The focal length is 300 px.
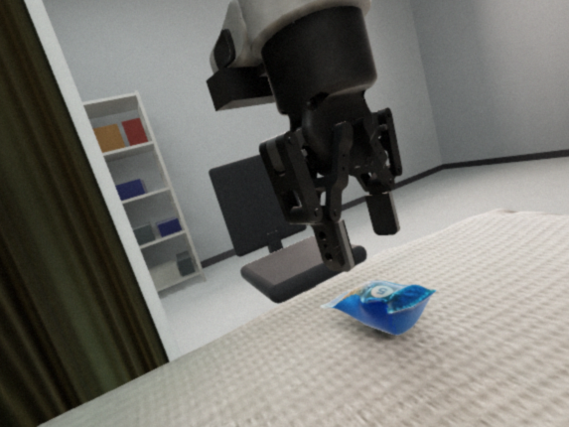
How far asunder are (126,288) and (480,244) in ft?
2.102

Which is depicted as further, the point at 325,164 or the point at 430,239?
the point at 430,239

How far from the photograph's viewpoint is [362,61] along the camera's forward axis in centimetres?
19.7

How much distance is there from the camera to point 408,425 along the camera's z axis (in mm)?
174

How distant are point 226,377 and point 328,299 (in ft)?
0.445

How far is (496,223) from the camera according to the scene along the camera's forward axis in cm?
41.1

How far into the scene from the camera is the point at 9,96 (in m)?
0.476

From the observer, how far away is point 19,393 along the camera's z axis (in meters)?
0.364

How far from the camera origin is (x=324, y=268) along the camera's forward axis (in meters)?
1.144

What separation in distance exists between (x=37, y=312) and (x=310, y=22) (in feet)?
1.649

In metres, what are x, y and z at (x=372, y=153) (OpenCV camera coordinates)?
(0.068, -0.046, 0.238)

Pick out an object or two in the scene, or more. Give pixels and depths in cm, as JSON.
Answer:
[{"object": "blue snack packet", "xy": [377, 309], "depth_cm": 23.7}]

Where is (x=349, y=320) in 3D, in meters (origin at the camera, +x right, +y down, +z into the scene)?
(0.061, 0.101, 0.290)

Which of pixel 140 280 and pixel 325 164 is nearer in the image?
pixel 325 164

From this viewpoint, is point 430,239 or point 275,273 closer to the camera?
point 430,239

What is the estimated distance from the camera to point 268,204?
1.486 m

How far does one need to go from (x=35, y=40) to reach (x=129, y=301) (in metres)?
0.548

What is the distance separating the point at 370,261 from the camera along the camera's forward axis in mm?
407
